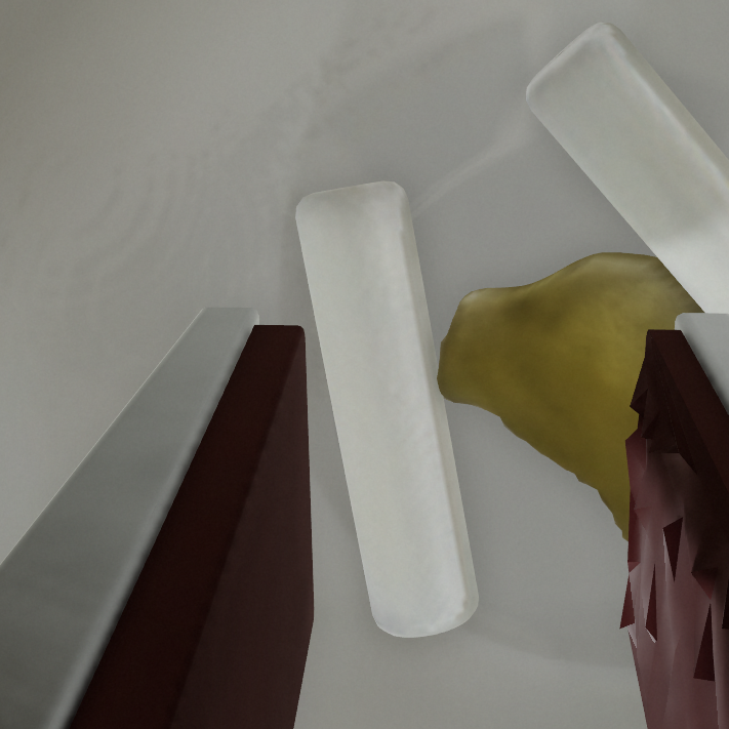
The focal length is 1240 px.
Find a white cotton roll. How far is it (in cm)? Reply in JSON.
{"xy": [400, 368], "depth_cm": 10.4}
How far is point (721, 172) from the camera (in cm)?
10.2
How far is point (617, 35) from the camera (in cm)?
10.0
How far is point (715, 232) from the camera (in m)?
0.101
